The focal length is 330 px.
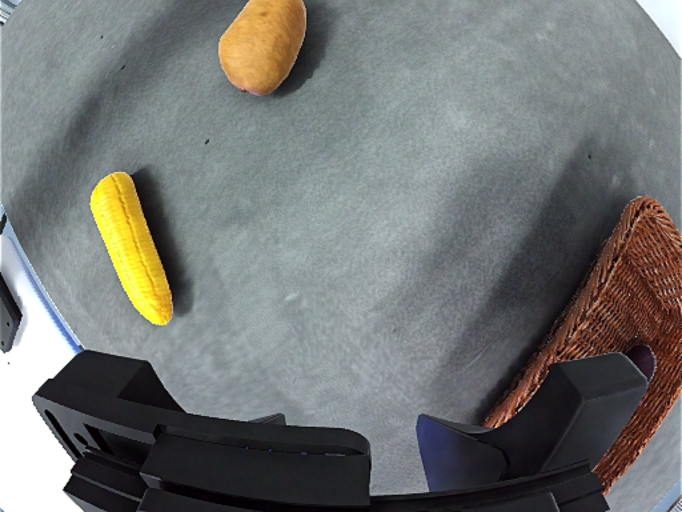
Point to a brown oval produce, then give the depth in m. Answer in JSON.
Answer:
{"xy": [259, 40], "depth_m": 0.187}

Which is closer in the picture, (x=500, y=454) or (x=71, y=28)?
(x=500, y=454)

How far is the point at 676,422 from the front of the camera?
0.797ft

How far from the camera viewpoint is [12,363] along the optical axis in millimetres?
270

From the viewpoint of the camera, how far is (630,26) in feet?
0.695

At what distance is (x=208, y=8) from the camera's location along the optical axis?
0.774ft

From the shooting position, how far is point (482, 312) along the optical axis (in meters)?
0.246

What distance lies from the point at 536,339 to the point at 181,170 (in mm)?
334

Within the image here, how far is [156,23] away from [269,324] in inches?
12.49

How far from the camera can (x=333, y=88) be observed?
23.8cm

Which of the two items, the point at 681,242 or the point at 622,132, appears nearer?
the point at 681,242

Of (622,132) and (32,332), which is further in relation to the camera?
(32,332)

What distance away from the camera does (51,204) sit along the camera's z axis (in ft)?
0.838

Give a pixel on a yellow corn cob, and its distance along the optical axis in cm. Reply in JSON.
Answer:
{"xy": [125, 206], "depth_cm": 21.8}

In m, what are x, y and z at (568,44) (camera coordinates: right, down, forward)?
(0.223, -0.207, 0.223)

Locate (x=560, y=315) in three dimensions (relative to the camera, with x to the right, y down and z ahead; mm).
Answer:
(187, 51, 236)

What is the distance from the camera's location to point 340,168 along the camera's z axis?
0.796ft

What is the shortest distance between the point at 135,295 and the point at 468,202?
265mm

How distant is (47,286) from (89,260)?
8.5cm
